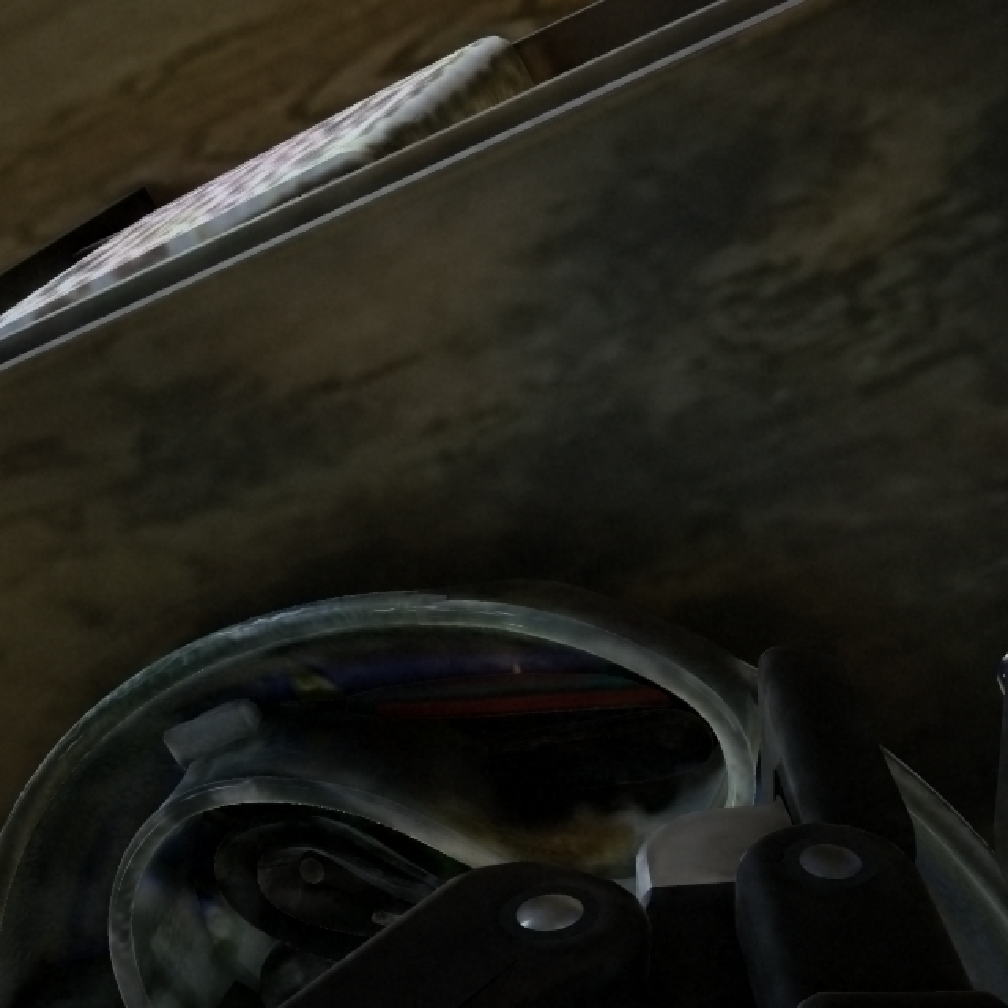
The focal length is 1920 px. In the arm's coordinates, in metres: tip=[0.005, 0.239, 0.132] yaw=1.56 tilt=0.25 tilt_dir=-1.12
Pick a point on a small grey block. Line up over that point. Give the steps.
Small grey block: at (237, 711)
Going straight down, the gripper lands at: (977, 144)
Gap right in the picture ≈ -0.151 m
Gap up in the picture ≈ -0.128 m
Picture right, in the arm's axes = (cos(yaw), sin(yaw)) = (cos(1.56), sin(1.56)) = (0.011, 1.000)
Picture up, in the arm's axes = (-sin(yaw), cos(yaw)) = (-1.000, 0.011)
Move = gap right * picture right + gap up * picture up = -0.151 * (0.011, 1.000) + (-0.128) * (-1.000, 0.011) = (0.126, -0.152) m
New position = tip + move = (0.005, 0.239) + (0.126, -0.152) = (0.131, 0.087) m
Distance to move = sqrt(0.126^2 + (-0.152)^2) = 0.197 m
Lined up before the move (within 0.02 m)? 0.197 >= 0.02, so no
